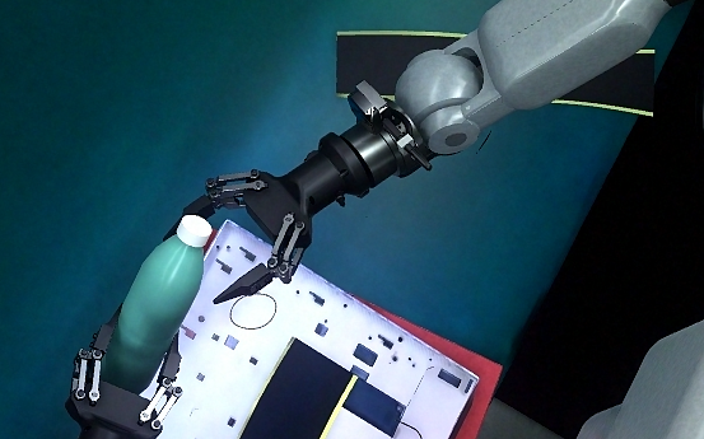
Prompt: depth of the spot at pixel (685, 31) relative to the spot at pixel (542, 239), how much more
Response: 1.4 feet

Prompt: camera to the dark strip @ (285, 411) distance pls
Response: 6.1 feet

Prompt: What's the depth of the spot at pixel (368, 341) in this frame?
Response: 6.3 feet

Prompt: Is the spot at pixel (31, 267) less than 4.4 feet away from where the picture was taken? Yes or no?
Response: no

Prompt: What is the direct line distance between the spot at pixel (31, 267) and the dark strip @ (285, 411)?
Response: 1.1 feet

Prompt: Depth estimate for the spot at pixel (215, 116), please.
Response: 6.6 feet

